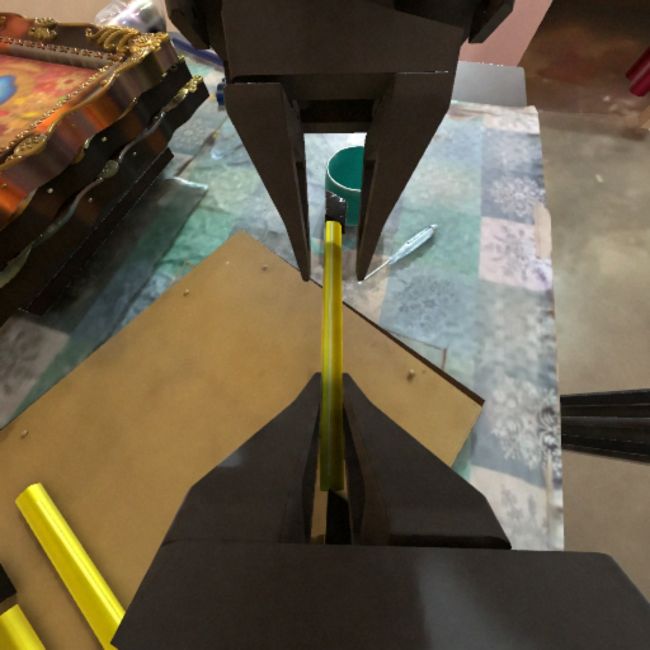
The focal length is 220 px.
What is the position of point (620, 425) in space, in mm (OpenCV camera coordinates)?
(447, 153, 341)

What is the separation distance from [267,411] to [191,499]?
0.151 meters

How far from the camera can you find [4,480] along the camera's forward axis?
0.170m

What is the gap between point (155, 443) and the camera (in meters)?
0.177

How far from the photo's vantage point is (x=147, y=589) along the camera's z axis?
30 millimetres

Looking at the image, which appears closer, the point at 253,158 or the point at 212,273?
the point at 253,158

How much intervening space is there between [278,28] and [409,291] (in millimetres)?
214

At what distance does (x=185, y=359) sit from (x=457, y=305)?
10.70 inches

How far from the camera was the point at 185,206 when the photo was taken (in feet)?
0.967

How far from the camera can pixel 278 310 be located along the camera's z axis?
21.5 cm

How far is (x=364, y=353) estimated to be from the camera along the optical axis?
0.199m

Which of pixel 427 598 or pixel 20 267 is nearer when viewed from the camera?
pixel 427 598

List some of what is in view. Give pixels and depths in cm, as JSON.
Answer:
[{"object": "small screwdriver", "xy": [403, 248], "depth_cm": 25.1}, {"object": "yellow strip", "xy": [43, 512], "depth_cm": 15.6}]

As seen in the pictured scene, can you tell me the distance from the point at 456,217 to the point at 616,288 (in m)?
1.413

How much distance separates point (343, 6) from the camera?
0.064 m

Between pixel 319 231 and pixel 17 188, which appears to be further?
pixel 319 231

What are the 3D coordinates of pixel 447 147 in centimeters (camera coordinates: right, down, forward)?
(17.9, -25.9, 33.0)

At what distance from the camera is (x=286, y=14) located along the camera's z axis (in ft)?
0.210
